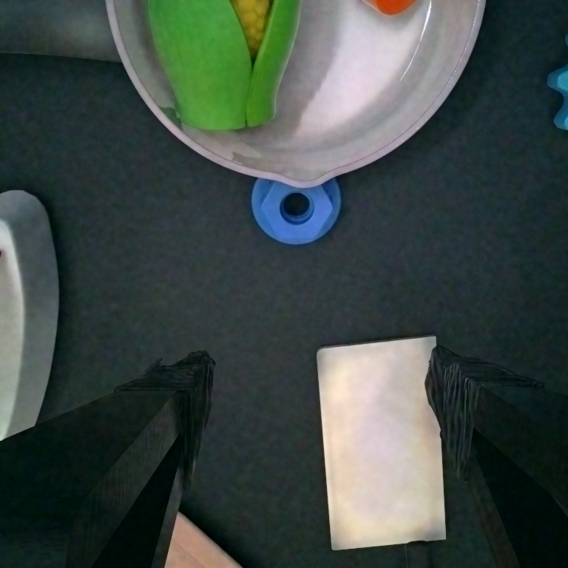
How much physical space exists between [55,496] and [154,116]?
0.18 m

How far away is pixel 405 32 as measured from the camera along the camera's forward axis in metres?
0.22

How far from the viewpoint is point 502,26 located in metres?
0.22

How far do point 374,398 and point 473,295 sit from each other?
61 mm

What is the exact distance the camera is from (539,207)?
0.799 feet

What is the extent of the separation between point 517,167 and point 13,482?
21.6cm

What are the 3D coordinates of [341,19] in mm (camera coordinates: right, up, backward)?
(20, 93, -217)

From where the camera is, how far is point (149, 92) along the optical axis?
201 mm

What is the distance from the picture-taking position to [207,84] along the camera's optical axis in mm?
188

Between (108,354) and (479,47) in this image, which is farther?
(108,354)

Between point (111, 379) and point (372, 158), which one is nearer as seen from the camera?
point (372, 158)

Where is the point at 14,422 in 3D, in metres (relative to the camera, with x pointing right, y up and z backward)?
(-0.110, -0.056, -0.251)

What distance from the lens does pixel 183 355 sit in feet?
0.87

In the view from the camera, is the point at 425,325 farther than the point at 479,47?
Yes

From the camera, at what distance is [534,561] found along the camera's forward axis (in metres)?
0.10

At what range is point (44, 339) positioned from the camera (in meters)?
0.25

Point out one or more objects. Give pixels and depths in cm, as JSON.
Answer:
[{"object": "white cleaver", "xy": [376, 502], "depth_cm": 28.6}, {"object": "toy vegetable", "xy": [188, 33], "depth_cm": 17.7}]
